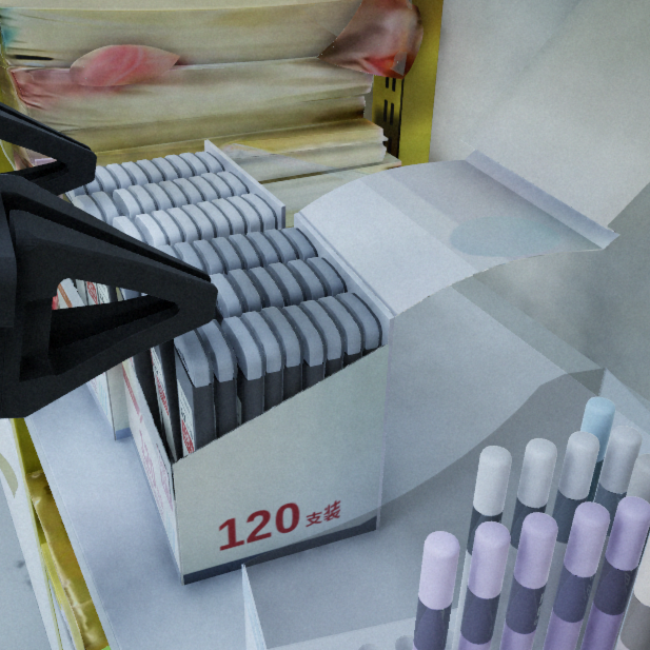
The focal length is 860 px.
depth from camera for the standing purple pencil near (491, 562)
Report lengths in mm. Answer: I'd say 214 millimeters.
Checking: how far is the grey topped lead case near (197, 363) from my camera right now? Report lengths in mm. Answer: It's roughly 323 millimeters from the lens.
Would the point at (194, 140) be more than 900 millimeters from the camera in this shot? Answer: No.
